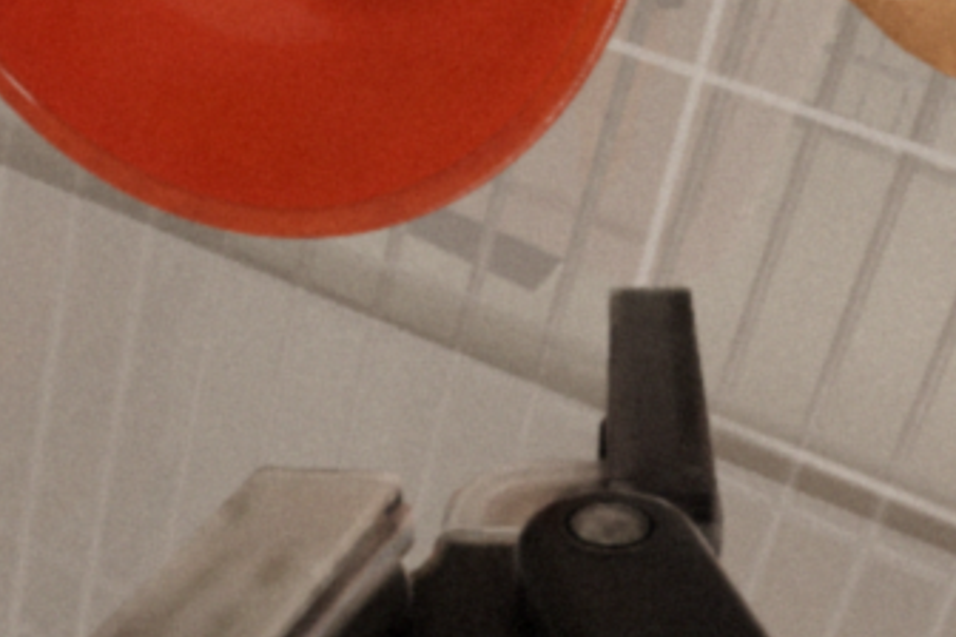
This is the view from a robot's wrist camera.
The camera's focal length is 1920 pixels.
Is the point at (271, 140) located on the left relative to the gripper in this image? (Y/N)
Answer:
Y.
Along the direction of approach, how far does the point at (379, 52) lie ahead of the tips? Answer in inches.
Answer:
8.6 in more.
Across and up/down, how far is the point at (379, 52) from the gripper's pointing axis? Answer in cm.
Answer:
Move the gripper 7.3 cm left and 3.9 cm down.
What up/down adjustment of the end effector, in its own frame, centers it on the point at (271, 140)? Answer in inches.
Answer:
The up/down move of the end effector in its own frame that lines it up with the point at (271, 140) is 2.1 in down.
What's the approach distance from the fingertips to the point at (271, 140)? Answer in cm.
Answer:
The point at (271, 140): 20.4 cm.
